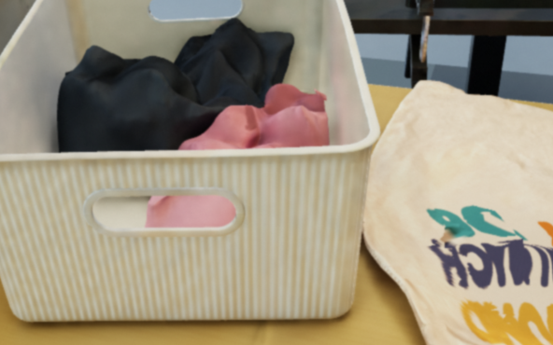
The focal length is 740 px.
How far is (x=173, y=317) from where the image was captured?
1.834 feet

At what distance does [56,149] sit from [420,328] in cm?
39.0

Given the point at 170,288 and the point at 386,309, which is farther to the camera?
the point at 386,309

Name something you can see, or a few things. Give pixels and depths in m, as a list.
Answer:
- white plastic bin (63,257): 0.521 m

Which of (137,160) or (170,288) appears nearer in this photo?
(137,160)

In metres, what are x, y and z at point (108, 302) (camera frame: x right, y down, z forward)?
(-0.126, 0.098, 0.549)

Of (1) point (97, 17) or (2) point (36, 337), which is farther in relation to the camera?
(1) point (97, 17)

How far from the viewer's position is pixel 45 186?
19.02 inches

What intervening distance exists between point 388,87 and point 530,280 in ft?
1.111

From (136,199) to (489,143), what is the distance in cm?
35.2

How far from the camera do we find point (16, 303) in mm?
551

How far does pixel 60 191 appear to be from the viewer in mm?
485

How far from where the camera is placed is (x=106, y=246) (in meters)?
0.516

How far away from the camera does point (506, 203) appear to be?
0.679 m

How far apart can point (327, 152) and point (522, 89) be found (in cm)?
219.2

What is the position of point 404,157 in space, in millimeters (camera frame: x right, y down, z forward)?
(123, -15, 730)

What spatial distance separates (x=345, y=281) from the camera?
1.783 feet

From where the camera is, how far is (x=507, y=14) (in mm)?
897
